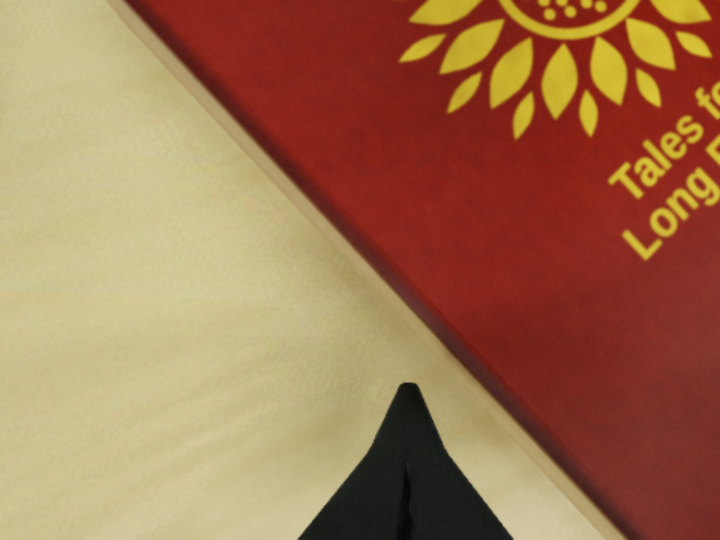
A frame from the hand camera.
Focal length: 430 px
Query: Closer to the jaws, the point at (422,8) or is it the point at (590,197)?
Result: the point at (590,197)
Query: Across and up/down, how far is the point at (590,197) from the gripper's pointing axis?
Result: 4.1 cm to the right, then 5.7 cm up
